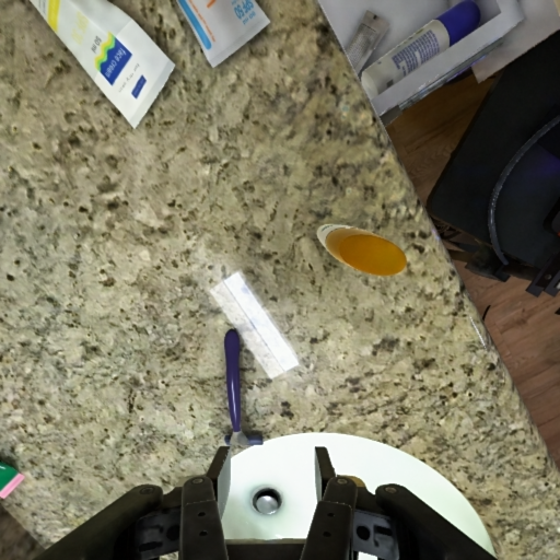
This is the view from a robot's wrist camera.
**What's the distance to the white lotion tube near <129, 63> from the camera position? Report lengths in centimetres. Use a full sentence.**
The depth of the white lotion tube near <129, 63> is 22.4 centimetres.

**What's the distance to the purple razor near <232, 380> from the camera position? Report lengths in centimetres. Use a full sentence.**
The depth of the purple razor near <232, 380> is 27.6 centimetres.

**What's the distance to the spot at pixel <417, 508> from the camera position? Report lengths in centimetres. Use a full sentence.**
The depth of the spot at pixel <417, 508> is 10.6 centimetres.

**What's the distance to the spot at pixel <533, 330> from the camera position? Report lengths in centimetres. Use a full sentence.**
The depth of the spot at pixel <533, 330> is 114.1 centimetres.

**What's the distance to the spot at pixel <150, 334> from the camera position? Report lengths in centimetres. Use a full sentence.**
The depth of the spot at pixel <150, 334> is 28.9 centimetres.

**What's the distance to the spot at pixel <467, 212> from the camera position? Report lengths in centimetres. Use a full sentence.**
The depth of the spot at pixel <467, 212> is 36.7 centimetres.

